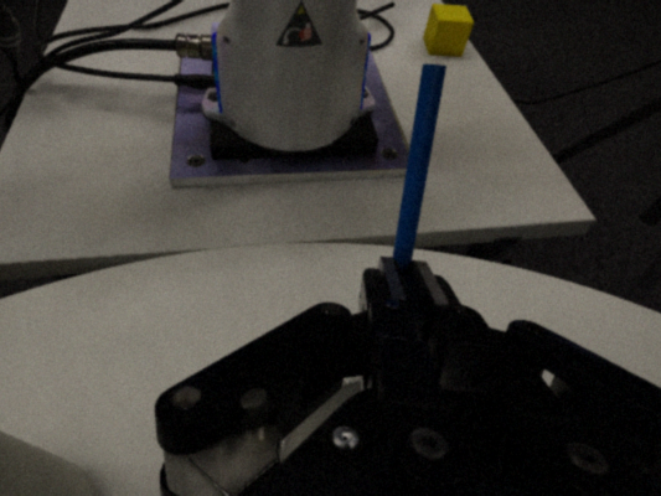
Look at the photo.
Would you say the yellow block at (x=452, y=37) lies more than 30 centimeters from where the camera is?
Yes.
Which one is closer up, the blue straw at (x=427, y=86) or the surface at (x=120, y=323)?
The blue straw at (x=427, y=86).
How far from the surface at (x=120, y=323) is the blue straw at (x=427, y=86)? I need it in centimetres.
28.5 centimeters.
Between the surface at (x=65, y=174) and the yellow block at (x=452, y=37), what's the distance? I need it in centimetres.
52.3 centimeters.
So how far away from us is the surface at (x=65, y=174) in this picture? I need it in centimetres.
40.3 centimeters.
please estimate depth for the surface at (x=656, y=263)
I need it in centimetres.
56.7 centimeters.
